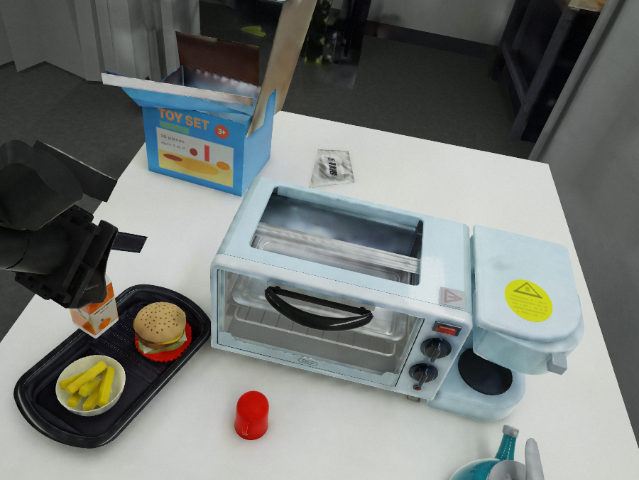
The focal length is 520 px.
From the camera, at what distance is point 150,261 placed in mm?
871

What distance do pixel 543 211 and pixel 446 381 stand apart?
0.570 meters

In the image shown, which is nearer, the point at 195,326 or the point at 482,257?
the point at 482,257

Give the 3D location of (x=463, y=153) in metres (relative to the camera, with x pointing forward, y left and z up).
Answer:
(1.263, -0.347, 0.209)

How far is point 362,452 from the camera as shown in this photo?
0.677 m

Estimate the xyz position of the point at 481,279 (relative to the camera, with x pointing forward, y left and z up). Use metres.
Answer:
(0.640, -0.199, -0.049)

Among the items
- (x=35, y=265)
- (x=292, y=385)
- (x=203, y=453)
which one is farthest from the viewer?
(x=292, y=385)

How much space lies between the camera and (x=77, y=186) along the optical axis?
1.606ft

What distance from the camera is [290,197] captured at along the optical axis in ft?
2.466

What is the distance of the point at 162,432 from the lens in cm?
66.1

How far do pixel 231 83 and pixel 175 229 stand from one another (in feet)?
1.047

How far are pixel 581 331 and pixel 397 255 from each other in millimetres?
239

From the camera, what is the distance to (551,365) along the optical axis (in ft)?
1.928

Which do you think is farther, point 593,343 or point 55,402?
point 593,343

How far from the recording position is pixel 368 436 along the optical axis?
2.279ft

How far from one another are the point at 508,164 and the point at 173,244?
0.807m

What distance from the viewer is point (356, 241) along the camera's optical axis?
770mm

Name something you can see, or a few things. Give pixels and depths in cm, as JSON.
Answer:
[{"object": "light blue toaster oven", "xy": [475, 343], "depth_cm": 63.3}, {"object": "juice carton", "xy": [98, 319], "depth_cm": 65.5}, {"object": "red toy cup", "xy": [253, 413], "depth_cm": 63.6}, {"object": "burger toy", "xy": [156, 340], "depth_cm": 69.9}, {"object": "blue cardboard box", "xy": [192, 121], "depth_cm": 94.3}]
